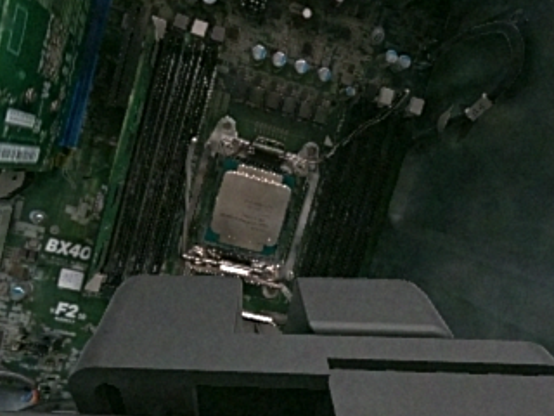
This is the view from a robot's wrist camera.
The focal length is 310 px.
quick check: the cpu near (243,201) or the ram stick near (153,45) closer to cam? the ram stick
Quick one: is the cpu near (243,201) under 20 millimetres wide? no
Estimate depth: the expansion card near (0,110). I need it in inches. 4.7 inches
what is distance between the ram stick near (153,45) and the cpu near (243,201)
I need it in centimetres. 9.8 centimetres
